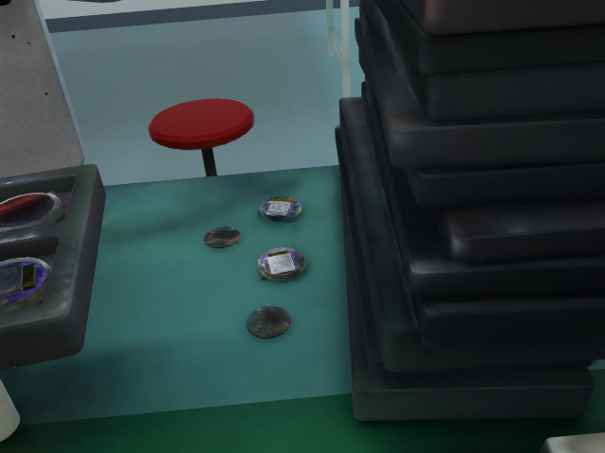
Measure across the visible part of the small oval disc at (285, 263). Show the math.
Real span ≈ 4.6 cm
Opposite edges: (258, 263), (305, 263)
Span in pixels = 305 - 258 = 47 px
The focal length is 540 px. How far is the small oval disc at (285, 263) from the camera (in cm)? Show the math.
Distance from the camera = focal length * real span / span in pixels = 540 * 4.6 / 47 = 52.9 cm
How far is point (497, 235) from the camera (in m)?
0.288
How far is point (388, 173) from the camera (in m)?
0.394
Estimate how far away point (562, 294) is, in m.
0.299
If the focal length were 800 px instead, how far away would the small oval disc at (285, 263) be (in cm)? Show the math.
Distance from the camera = focal length * real span / span in pixels = 800 * 4.6 / 47 = 78.3 cm
